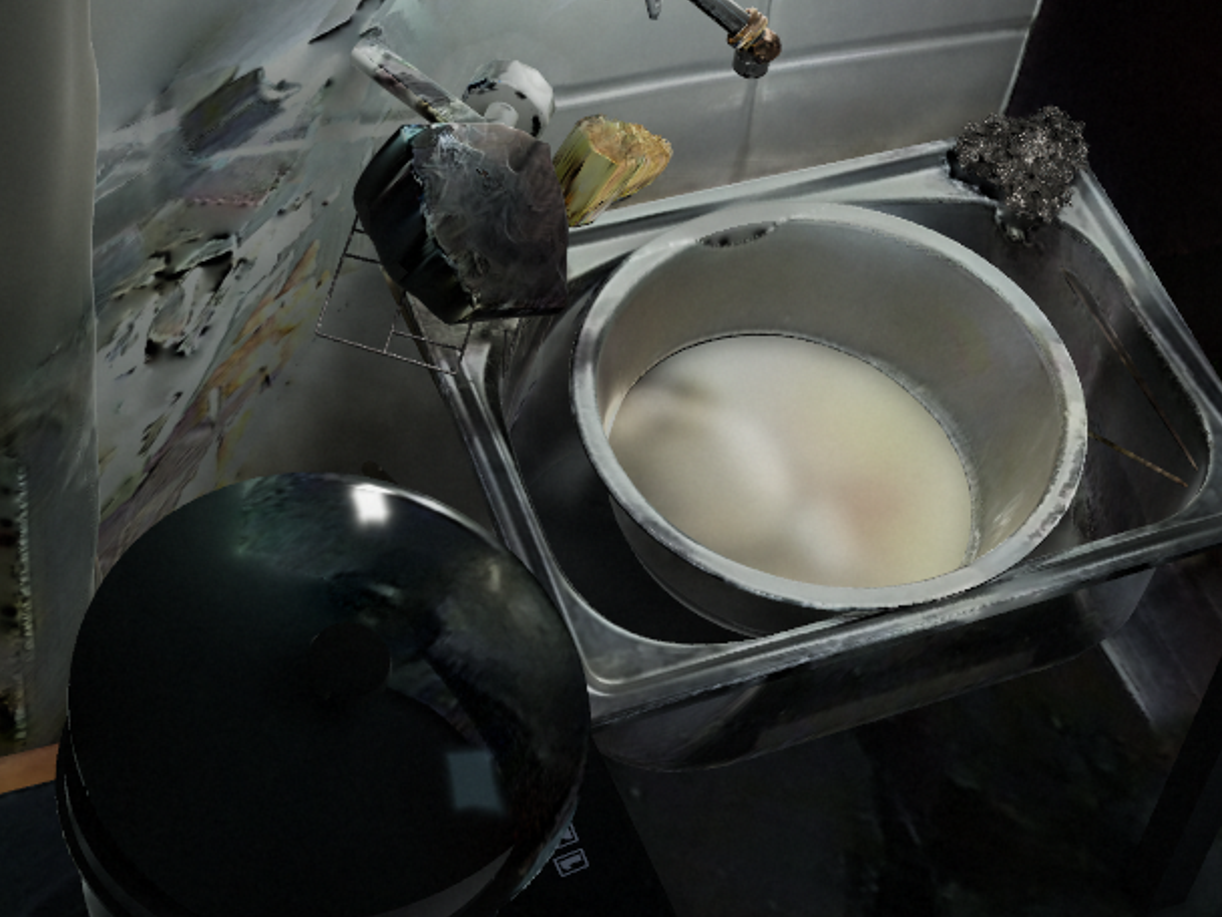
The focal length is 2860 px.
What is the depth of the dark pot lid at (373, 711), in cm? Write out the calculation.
Real size ≈ 26.7 cm
Edges: (68, 676), (590, 736)
Size in pixels = √((590 − 68)² + (736 − 676)²) = 525 px
Depth = focal length × real size / size in pixels = 2860 × 26.7 / 525 = 145.5 cm
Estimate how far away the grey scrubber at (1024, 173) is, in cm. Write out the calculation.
Real size ≈ 7.8 cm
Edges: (1016, 118), (1031, 218)
Size in pixels = √((1031 − 1016)² + (218 − 118)²) = 101 px
Depth = focal length × real size / size in pixels = 2860 × 7.8 / 101 = 220.9 cm
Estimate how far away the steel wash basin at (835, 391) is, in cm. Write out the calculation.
Real size ≈ 36.4 cm
Edges: (587, 455), (1068, 357)
Size in pixels = √((1068 − 587)² + (455 − 357)²) = 491 px
Depth = focal length × real size / size in pixels = 2860 × 36.4 / 491 = 212.0 cm
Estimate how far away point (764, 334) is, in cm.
217.9
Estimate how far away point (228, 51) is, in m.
1.913
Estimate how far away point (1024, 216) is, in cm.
215.4
